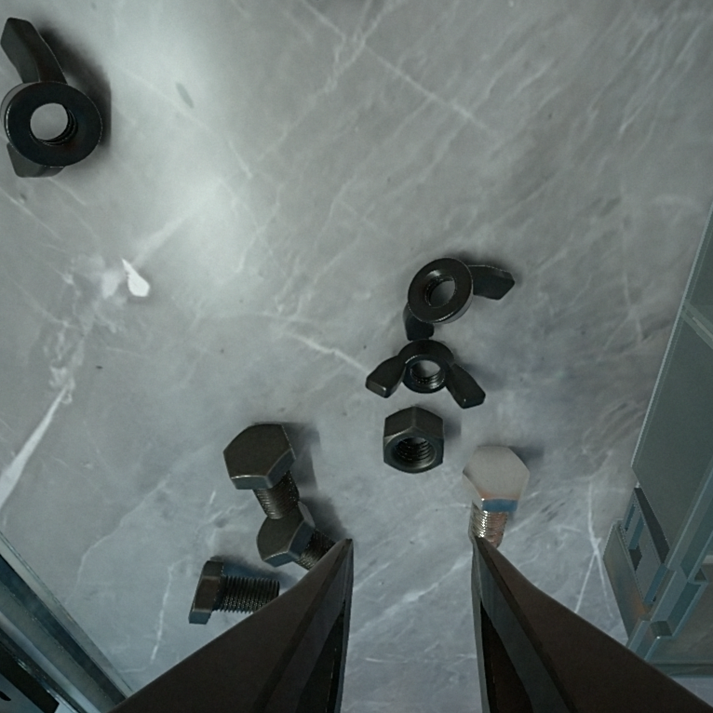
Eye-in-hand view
[request] which way to nudge the arm for the silver screw at 491,501, left or right
[reply] right
[request] Is it an upward or downward move in the gripper's image to point at the black wing nut at 411,352?
[reply] up
[request] Looking at this frame, should the TCP go left to align with the black screw at 268,475?
[reply] Yes.
[request] The black nut at 396,451 sideways from the fingers: how far? Use metres.
[reply] 0.007 left
[request] Tell me whether the jaws would still fall short of the black wing nut at 411,352 once pushed 0.026 meters along their axis.
[reply] Yes.
